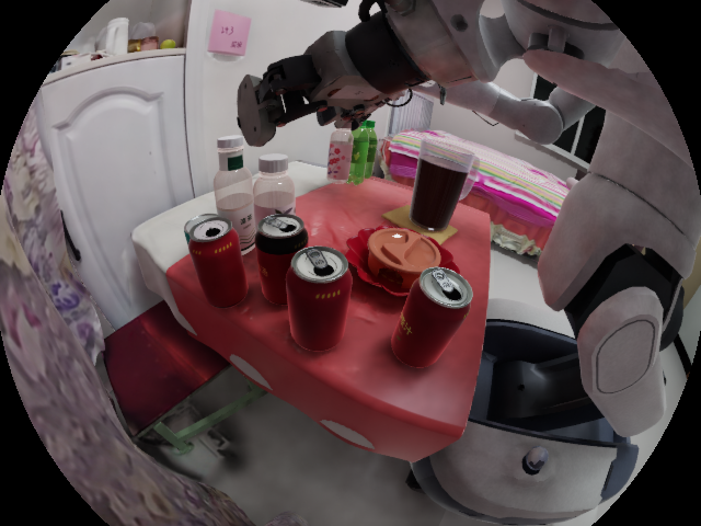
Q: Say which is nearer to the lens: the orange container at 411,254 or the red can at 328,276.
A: red can
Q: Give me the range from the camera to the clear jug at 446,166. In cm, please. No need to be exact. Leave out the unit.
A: 43
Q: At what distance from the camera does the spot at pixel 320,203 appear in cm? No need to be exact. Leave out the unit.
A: 61
